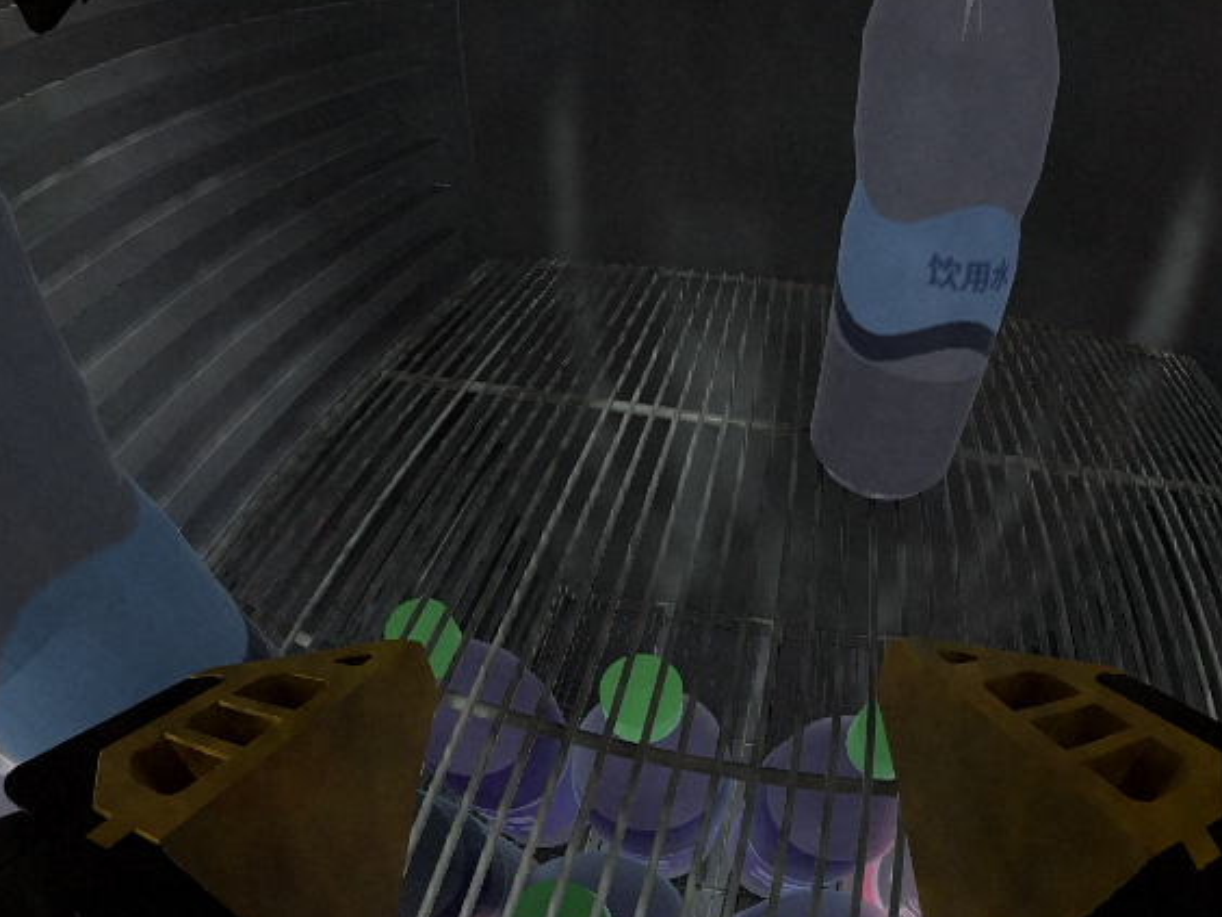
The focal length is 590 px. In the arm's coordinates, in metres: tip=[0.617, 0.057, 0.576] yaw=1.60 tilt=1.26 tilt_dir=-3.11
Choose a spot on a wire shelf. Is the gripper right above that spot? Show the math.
Wire shelf: pixel (495, 712)
Spot straight below the gripper: (672, 895)
Offset right in the image ≈ -0.046 m
Offset up in the image ≈ 0.018 m
Image right, in the arm's axes = (cos(yaw), sin(yaw)) = (cos(1.60), sin(1.60)) = (-0.029, 1.000)
Image up, in the arm's axes = (-sin(yaw), cos(yaw)) = (-1.000, -0.029)
Move = offset right * image right + offset up * image up = -0.046 * (-0.029, 1.000) + 0.018 * (-1.000, -0.029) = (-0.017, -0.047) m
New position = tip + move = (0.617, 0.057) + (-0.017, -0.047) = (0.600, 0.010) m
Length of the move = sqrt((-0.017)^2 + (-0.047)^2) = 0.050 m
Lined up (within 0.02 m)? 0.050 >= 0.02, so no
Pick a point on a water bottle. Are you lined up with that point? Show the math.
Water bottle: pixel (921, 252)
Spot straight below the gripper: (672, 895)
Offset right in the image ≈ 0.071 m
Offset up in the image ≈ 0.094 m
Image right, in the arm's axes = (cos(yaw), sin(yaw)) = (cos(1.60), sin(1.60)) = (-0.029, 1.000)
Image up, in the arm's axes = (-sin(yaw), cos(yaw)) = (-1.000, -0.029)
Move = offset right * image right + offset up * image up = 0.071 * (-0.029, 1.000) + 0.094 * (-1.000, -0.029) = (-0.096, 0.068) m
New position = tip + move = (0.617, 0.057) + (-0.096, 0.068) = (0.521, 0.125) m
Length of the move = sqrt((-0.096)^2 + 0.068^2) = 0.118 m
Lined up (within 0.02 m)? 0.118 >= 0.02, so no
